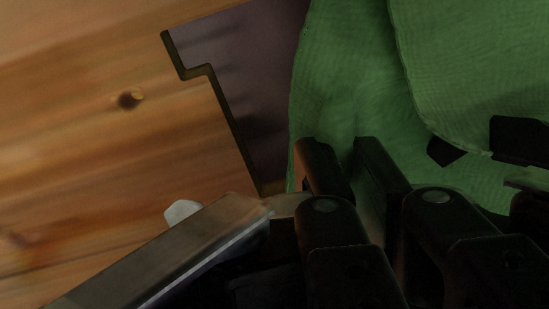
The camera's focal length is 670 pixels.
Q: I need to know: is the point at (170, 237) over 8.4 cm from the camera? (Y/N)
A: Y
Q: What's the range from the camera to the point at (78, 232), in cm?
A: That's 30.8 cm.
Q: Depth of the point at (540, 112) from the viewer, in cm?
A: Somewhere near 17.6 cm.
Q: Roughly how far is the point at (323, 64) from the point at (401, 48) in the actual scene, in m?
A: About 0.019 m, straight-line.
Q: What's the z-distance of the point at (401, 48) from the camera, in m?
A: Its depth is about 0.159 m.
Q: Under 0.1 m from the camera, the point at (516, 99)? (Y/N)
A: N
